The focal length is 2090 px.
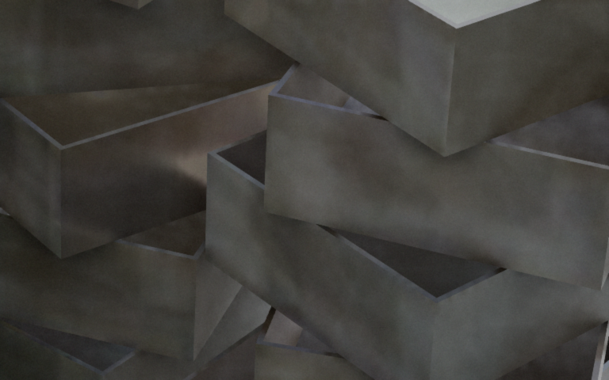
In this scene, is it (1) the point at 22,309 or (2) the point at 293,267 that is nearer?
(2) the point at 293,267

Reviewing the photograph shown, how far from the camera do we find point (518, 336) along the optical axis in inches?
24.52

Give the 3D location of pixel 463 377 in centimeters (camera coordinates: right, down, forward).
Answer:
(4.7, 5.5, 61.2)

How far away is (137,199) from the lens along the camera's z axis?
0.67m

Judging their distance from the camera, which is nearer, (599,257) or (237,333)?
(599,257)

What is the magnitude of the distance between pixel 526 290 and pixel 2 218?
17.9 cm

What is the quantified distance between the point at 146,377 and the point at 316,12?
6.26 inches

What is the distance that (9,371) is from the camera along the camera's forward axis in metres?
0.71

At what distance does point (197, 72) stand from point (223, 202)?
0.172ft

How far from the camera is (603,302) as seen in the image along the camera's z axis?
0.65m

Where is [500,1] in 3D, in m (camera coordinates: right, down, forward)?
(0.062, -0.059, 0.656)

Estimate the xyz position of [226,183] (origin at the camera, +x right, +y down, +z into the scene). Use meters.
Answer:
(-0.024, -0.002, 0.649)

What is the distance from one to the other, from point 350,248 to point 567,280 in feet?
0.21

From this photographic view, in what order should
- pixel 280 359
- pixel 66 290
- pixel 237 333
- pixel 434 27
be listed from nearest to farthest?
pixel 434 27, pixel 280 359, pixel 66 290, pixel 237 333

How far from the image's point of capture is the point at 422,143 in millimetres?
593

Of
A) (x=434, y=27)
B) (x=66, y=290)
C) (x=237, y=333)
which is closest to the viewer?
(x=434, y=27)

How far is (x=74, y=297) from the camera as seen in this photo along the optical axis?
690 mm

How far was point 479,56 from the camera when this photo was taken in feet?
1.86

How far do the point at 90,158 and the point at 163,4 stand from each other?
5.6cm

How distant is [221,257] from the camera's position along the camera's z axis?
2.182 ft

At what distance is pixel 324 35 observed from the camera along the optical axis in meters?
0.61

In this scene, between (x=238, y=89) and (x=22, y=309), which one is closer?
(x=22, y=309)

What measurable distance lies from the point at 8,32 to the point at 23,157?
0.04 meters
